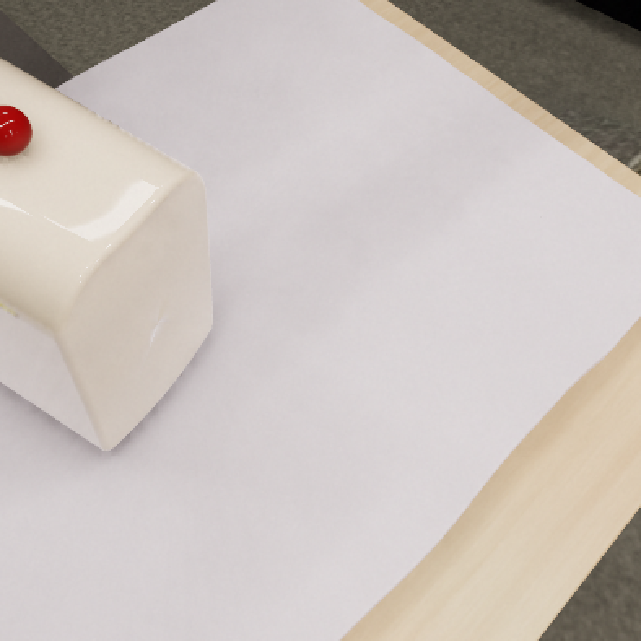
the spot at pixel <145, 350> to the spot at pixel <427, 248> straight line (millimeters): 268
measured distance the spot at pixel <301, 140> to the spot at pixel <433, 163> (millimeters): 118
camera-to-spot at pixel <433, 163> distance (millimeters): 704
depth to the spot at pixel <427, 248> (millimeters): 659
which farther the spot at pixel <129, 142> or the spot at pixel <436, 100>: spot at pixel <436, 100>
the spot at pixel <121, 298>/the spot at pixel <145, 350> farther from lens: spot at pixel <145, 350>
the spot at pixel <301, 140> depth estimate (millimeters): 706
